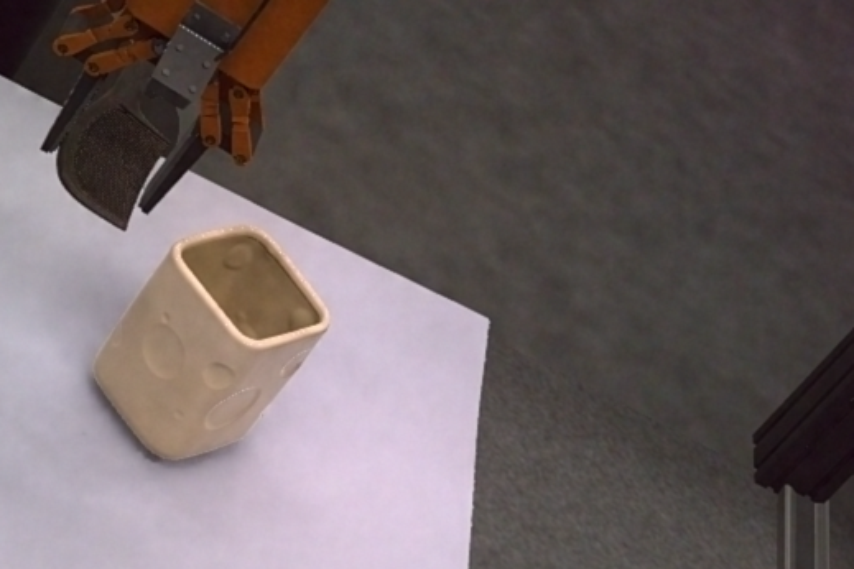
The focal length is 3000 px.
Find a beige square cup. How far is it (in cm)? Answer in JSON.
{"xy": [186, 347], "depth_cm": 166.4}
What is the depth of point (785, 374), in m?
3.344
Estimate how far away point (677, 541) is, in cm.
302.8
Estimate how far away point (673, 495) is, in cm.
307.8
